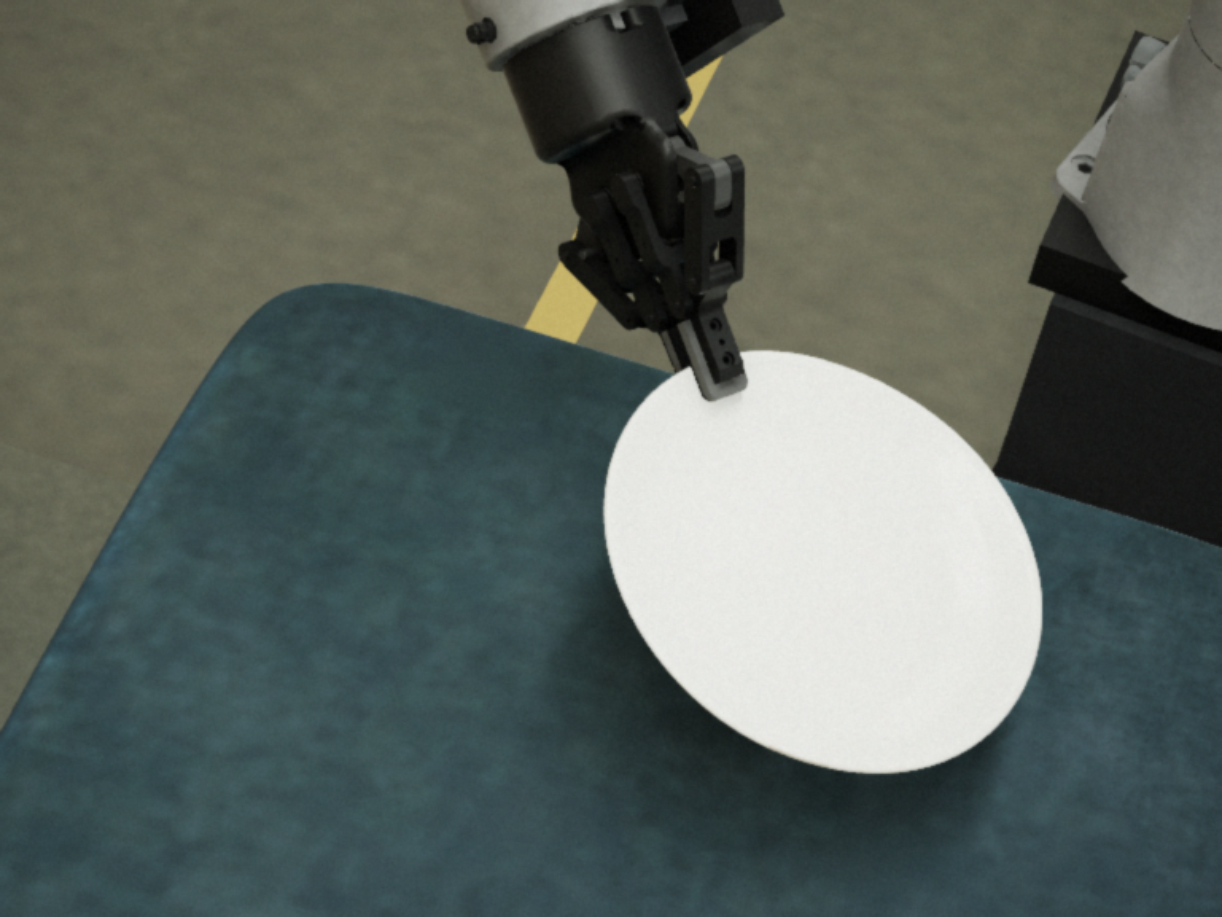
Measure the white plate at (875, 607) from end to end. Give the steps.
Actual size ~ 20.8 cm
Edges: (652, 392), (991, 731)
Size in the image = sqrt((991 - 652)**2 + (731 - 392)**2) = 479 px
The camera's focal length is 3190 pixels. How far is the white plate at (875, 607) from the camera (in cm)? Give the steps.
Distance = focal length * actual size / size in the image = 3190 * 20.8 / 479 = 138.5 cm
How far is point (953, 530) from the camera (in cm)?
143.4
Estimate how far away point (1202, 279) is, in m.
1.637
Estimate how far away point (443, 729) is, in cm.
142.4
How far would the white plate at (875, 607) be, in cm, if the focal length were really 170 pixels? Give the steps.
Distance = focal length * actual size / size in the image = 170 * 20.8 / 479 = 7.4 cm
